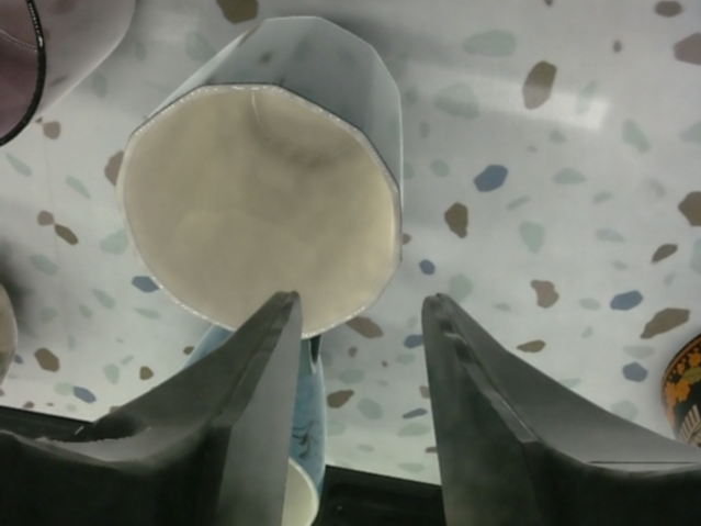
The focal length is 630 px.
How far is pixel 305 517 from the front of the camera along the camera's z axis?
27.4 cm

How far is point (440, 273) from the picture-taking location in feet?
1.046

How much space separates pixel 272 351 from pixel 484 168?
0.201 metres

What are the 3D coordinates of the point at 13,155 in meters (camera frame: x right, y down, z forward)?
(-0.161, -0.051, 0.301)

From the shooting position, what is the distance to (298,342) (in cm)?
14.6

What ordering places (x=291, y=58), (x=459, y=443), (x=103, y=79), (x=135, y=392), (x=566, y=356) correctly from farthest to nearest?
1. (x=135, y=392)
2. (x=566, y=356)
3. (x=103, y=79)
4. (x=291, y=58)
5. (x=459, y=443)

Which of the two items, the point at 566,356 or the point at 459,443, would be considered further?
the point at 566,356

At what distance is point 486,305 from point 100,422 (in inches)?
10.64

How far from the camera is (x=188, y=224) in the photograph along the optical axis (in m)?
0.215

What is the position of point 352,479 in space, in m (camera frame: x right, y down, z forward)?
(0.001, 0.142, 0.413)

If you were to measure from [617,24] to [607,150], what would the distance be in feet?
0.175

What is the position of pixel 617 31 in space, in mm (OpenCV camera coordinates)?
(104, -91, 246)

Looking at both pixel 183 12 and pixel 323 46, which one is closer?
pixel 323 46

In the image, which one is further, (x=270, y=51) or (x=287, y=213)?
(x=287, y=213)

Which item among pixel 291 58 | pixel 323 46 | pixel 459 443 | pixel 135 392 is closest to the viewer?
pixel 459 443

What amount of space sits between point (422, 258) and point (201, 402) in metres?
0.238

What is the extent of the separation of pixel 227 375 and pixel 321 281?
124 mm

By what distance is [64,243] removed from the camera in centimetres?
32.8

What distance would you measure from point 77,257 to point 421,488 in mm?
256

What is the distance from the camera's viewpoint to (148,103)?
0.280 m

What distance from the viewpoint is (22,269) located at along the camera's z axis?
0.341 metres

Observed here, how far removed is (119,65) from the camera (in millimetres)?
271

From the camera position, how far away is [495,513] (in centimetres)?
8.4
